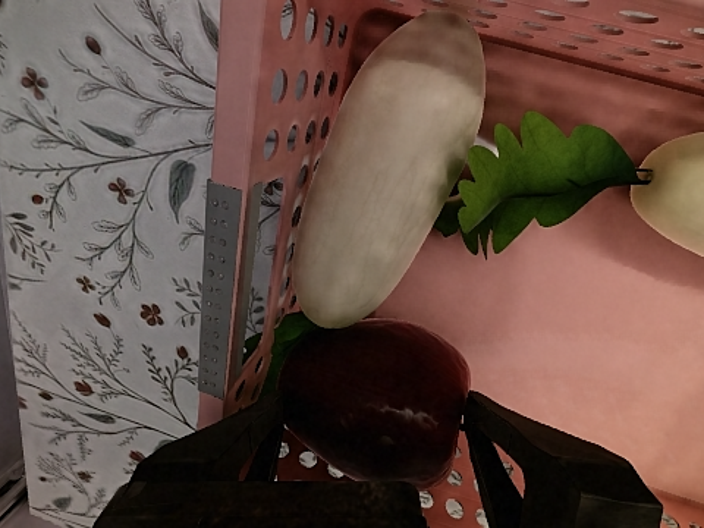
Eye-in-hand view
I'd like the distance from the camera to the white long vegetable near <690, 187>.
Around 0.115 meters.

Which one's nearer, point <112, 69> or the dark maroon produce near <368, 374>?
The dark maroon produce near <368, 374>.

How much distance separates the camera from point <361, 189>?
Around 0.126 meters.

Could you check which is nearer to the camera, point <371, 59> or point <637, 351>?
Point <371, 59>.

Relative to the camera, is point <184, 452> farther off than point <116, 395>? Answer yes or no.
No.

